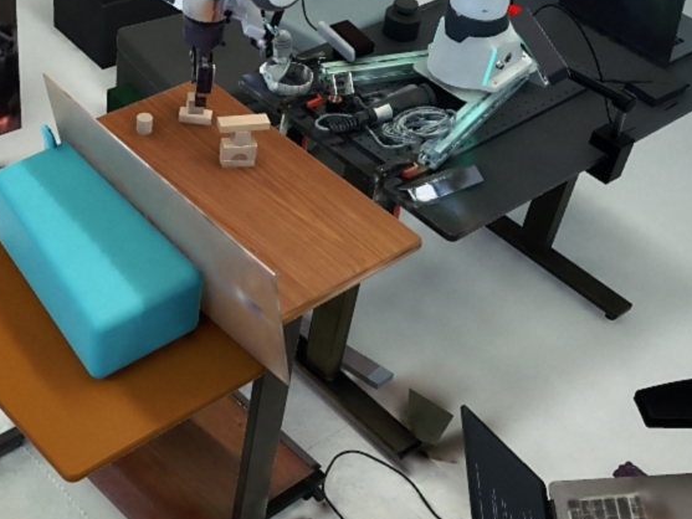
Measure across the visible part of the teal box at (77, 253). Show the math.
Physical size ~ 22.4 cm
Endpoints: (31, 285), (138, 213)
Size in pixels = sqrt((138 - 31)**2 + (285 - 213)**2) = 129 px
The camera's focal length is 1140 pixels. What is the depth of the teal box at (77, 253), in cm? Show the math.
Depth = focal length * physical size / size in pixels = 1140 * 22.4 / 129 = 198.0 cm
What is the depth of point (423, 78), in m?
2.365
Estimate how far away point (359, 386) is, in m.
2.688
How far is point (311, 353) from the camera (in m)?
2.694
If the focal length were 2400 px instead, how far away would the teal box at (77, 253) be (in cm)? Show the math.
Depth = focal length * physical size / size in pixels = 2400 * 22.4 / 129 = 416.7 cm
